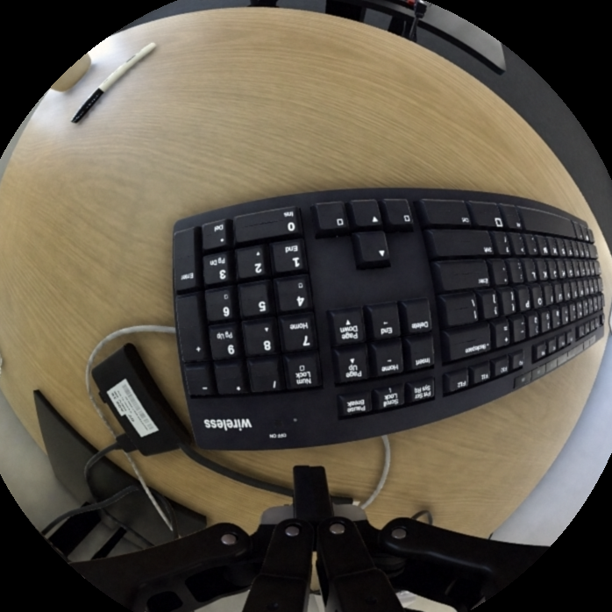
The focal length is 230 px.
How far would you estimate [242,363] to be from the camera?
11.2 cm

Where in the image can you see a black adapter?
(130, 404)

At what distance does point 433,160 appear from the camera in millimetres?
132

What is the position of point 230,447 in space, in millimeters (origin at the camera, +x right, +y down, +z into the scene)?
(-43, 80, 111)

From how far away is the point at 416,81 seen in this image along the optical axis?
0.125 m

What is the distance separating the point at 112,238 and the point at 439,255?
226 millimetres

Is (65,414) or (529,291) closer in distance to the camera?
(529,291)

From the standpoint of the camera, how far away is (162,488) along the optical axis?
152 mm

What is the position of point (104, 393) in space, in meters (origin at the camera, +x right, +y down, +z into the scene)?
(-0.159, 0.067, 0.127)

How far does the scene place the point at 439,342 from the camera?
11.4 cm

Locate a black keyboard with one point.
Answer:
(448, 301)

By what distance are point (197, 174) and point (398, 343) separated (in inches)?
6.46

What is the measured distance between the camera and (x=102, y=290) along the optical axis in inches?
5.39

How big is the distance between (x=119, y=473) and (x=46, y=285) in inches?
8.42

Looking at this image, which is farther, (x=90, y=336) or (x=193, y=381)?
(x=90, y=336)

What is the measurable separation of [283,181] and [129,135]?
0.160m

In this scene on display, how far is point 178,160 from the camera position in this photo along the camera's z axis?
0.427ft

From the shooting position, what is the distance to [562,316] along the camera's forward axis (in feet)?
0.354
